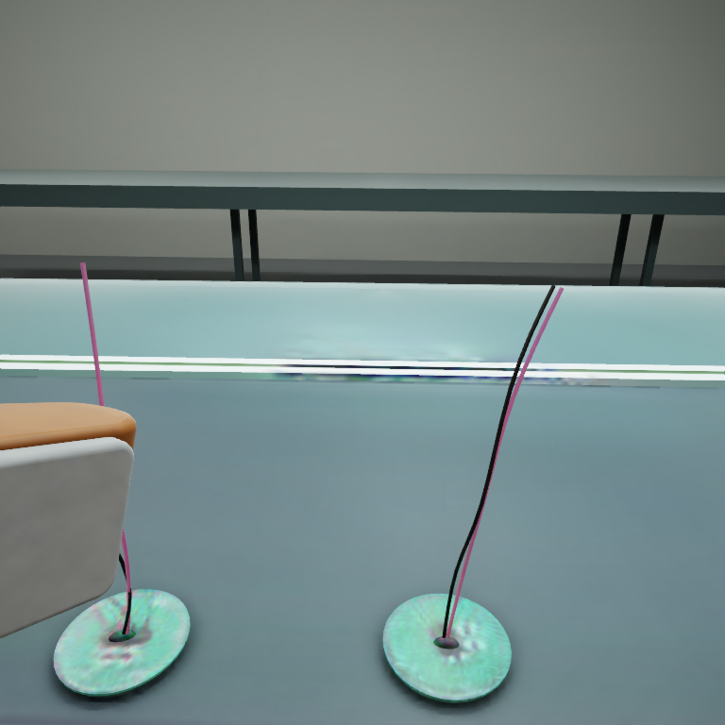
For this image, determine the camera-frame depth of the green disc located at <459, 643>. Approx. 26.4 cm
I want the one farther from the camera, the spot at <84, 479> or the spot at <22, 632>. The spot at <22, 632>
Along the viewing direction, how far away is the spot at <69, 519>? Approx. 7.1 cm
